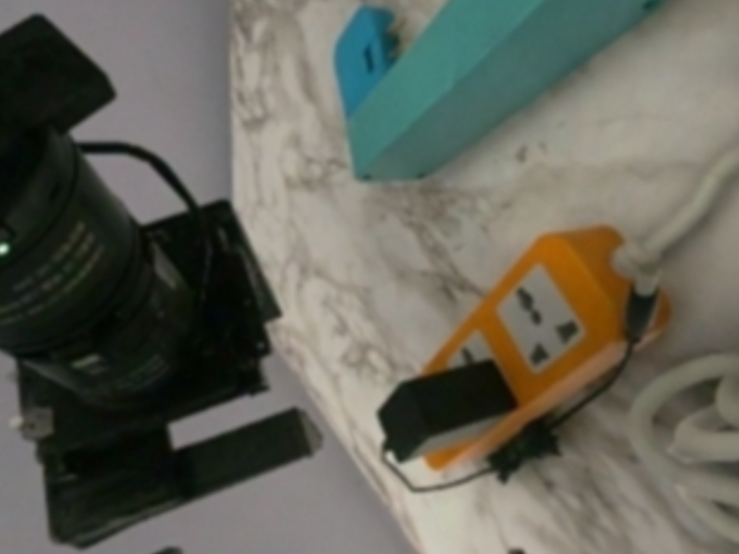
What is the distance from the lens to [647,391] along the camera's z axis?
17.8cm

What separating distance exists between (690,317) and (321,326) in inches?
13.12

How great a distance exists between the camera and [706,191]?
176 mm

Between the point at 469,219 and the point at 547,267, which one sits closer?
the point at 547,267

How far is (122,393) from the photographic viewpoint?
187 millimetres

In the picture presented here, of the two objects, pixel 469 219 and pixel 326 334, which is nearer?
pixel 469 219

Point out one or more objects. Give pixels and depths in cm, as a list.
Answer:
- black power adapter plug (474, 405): 21.8 cm

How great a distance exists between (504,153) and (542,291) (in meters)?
0.084

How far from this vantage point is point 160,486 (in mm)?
200

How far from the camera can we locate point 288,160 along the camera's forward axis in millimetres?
500

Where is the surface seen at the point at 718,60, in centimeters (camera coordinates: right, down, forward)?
(11.2, -6.8, 17.7)

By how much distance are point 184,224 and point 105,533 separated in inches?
5.39

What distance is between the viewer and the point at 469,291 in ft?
0.975

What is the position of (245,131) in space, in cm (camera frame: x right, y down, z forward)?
(-13.6, -15.5, 59.5)

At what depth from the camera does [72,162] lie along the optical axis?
13.1 cm

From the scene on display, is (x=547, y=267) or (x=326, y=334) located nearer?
(x=547, y=267)

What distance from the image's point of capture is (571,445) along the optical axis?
0.806ft

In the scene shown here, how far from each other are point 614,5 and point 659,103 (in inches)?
1.47
